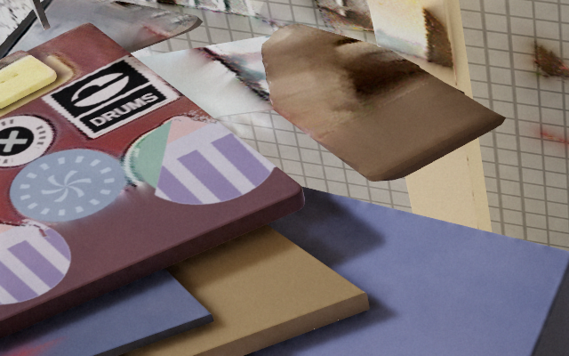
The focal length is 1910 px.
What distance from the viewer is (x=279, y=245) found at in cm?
132.3

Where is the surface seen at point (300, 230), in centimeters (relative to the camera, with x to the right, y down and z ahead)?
(1.1, 3.7, 135.7)

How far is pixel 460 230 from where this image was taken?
1337 millimetres

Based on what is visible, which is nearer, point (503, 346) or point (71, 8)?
point (503, 346)

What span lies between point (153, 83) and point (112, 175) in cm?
8.9

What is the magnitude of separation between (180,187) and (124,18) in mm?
202

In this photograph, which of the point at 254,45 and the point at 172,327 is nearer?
the point at 172,327

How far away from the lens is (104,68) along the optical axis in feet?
4.634

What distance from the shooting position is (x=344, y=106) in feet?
4.536

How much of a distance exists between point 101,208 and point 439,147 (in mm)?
241

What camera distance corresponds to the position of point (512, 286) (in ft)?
4.262

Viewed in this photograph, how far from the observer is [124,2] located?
4.884ft

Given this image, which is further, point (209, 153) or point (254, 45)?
point (254, 45)

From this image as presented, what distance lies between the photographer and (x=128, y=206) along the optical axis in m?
1.324

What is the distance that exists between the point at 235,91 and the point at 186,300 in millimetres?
199

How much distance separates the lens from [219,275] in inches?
51.72

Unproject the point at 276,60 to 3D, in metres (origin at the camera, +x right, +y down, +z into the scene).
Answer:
(-0.006, -0.087, 1.421)
